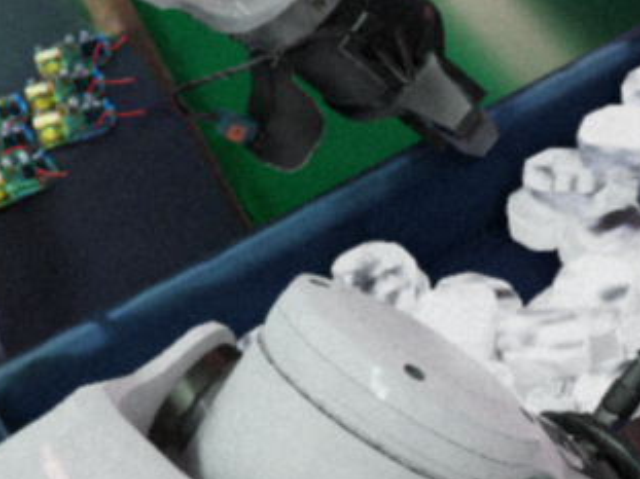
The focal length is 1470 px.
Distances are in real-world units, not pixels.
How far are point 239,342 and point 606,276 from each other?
0.196 m

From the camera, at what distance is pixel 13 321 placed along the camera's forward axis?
0.914 m

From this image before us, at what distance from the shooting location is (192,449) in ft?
1.233

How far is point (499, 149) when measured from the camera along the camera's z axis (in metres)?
0.826

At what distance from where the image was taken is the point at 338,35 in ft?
2.267

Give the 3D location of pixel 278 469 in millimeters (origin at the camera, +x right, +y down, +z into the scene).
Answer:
(-10, 55, 349)

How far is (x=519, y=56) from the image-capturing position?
1.010 m

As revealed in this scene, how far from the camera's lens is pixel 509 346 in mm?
715

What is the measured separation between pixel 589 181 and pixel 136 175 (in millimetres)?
331

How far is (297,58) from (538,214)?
0.648ft

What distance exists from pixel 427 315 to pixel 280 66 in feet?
0.460

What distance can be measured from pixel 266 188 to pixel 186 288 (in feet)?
0.695

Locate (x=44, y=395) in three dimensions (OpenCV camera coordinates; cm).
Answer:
(-14.0, 8.0, 74.6)

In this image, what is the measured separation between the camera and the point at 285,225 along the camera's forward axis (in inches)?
30.65

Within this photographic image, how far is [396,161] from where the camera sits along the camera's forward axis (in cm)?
80.1

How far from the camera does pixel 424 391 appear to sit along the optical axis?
34.1cm

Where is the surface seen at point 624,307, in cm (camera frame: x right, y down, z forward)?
(15.0, 3.3, 72.4)
